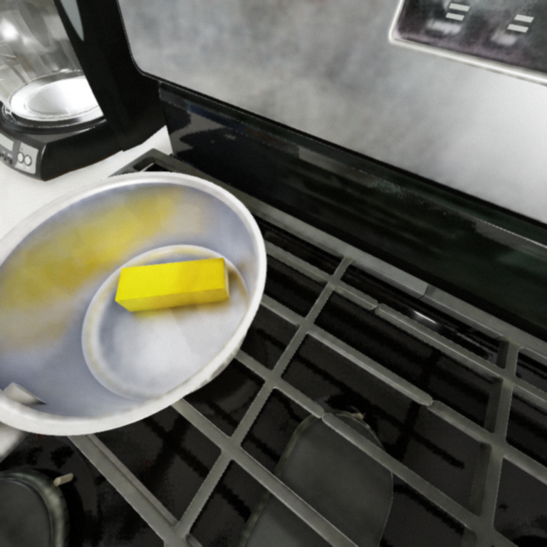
<question>How far from point (465, 398) is the yellow block at (167, 288) in centimetres? Round it.</question>
<answer>About 29 cm</answer>
<question>how far is point (137, 137) from point (218, 61) in real life
Answer in centimetres. Round it.</question>
<answer>About 23 cm</answer>
<question>Need depth of the stove grate at (498, 403) from the camera. Answer in centimetres. Round it.</question>
<answer>About 18 cm</answer>
<question>So how far away from us is the yellow block at (167, 288) in this picture in centimetres? Round it.</question>
<answer>About 18 cm</answer>
<question>Is point (137, 137) at a shallower depth than point (521, 449)?</question>
<answer>Nope</answer>
<question>Along the viewing direction, how far away is point (465, 398) in centimetres? Round it.</question>
<answer>About 23 cm</answer>
<question>What's the z-distance of point (383, 537) from the camera in centimetres? Round it.</question>
<answer>About 18 cm</answer>
